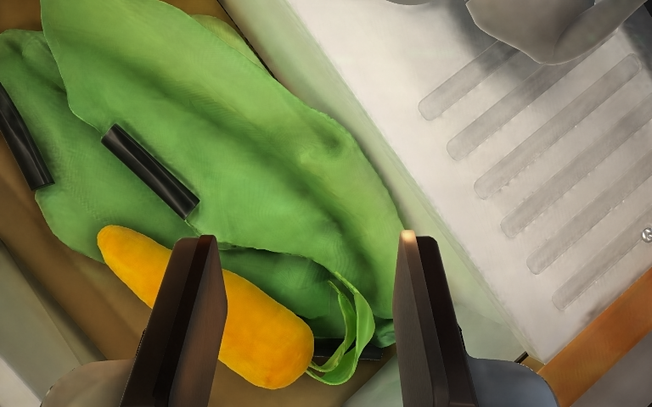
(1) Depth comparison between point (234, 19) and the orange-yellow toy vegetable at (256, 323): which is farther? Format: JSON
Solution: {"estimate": "point (234, 19)"}
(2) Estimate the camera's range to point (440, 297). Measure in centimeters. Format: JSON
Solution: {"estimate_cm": 8.6}
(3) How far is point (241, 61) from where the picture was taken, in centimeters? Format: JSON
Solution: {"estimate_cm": 23.3}
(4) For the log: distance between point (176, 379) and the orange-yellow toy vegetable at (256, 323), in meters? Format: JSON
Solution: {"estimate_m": 0.151}
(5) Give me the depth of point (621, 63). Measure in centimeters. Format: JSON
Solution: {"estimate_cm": 21.3}
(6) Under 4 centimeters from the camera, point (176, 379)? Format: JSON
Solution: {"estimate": false}
